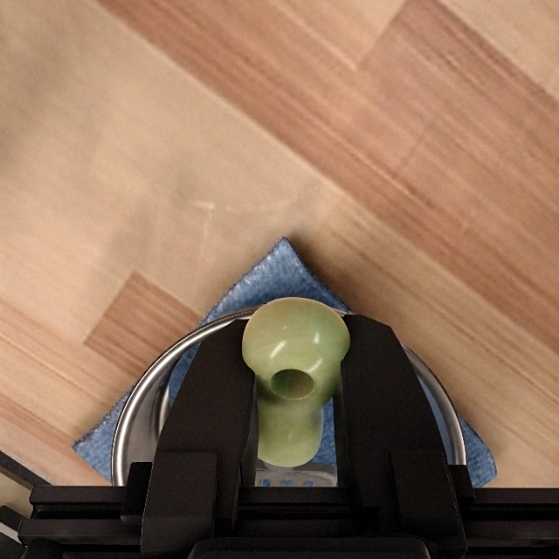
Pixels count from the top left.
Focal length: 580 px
The spot at (228, 172) lies at roughly 18.0 centimetres from the camera.
Looking through the camera, the blue cloth at pixel (292, 275) is about 17.4 centimetres away.
The spot at (1, 244) appears at a camera distance of 18.4 centimetres.
